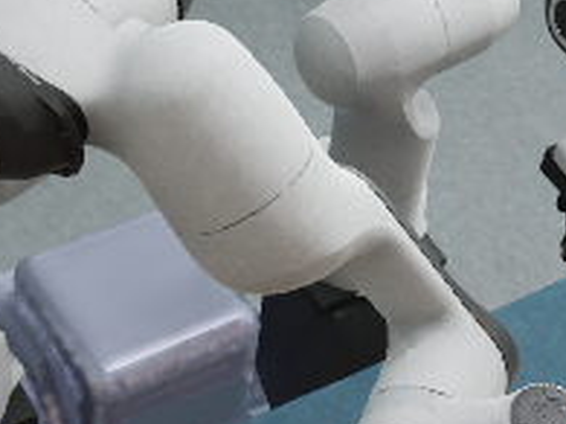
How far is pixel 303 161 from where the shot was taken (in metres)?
0.934

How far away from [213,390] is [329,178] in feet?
2.334

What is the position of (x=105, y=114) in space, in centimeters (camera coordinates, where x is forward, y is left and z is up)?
(91.6, 10.7, 5.9)

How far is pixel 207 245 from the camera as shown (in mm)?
940

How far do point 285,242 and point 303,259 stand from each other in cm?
2.0

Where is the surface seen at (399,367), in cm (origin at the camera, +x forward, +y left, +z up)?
(109.1, -8.6, -11.5)

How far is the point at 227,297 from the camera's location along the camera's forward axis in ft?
5.255

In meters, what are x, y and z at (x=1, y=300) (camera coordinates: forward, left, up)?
(1.665, 0.309, -0.099)

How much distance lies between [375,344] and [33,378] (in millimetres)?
394

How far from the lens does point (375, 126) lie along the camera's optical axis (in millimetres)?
1462

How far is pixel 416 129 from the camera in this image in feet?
4.869

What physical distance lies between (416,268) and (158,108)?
0.268 meters

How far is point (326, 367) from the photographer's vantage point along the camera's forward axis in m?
1.705

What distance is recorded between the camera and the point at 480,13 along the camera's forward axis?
143.2cm

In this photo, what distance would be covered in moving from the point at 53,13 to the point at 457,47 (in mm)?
598

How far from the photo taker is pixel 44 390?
5.288 ft

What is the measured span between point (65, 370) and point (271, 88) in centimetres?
71.2

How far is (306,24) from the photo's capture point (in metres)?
1.389
